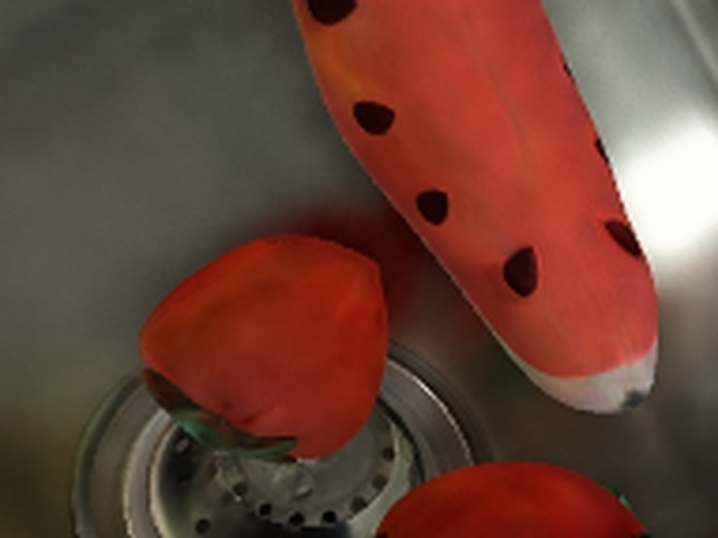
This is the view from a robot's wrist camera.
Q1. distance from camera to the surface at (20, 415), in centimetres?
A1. 19.4

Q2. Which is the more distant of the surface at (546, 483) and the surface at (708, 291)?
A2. surface at (708, 291)

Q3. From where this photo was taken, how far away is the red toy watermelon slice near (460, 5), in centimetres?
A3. 9.9

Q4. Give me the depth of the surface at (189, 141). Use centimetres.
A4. 16.1

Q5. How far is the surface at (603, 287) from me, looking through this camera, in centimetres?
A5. 10.0

